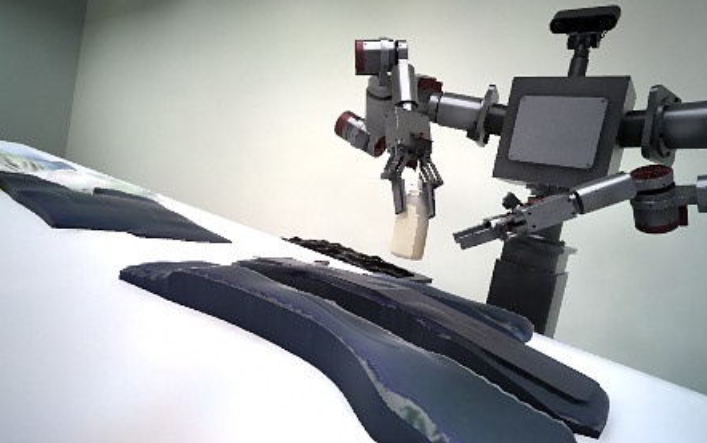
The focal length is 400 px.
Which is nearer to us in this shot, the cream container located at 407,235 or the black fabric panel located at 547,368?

The black fabric panel

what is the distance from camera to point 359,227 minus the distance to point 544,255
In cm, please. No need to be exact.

150 cm

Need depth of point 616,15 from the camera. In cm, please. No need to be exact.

93 cm

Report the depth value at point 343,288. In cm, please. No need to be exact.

58 cm

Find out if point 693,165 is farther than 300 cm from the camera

No

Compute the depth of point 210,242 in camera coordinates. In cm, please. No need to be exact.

89 cm

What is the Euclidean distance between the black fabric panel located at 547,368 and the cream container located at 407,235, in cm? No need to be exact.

31 cm

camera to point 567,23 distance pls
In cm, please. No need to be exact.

100 cm

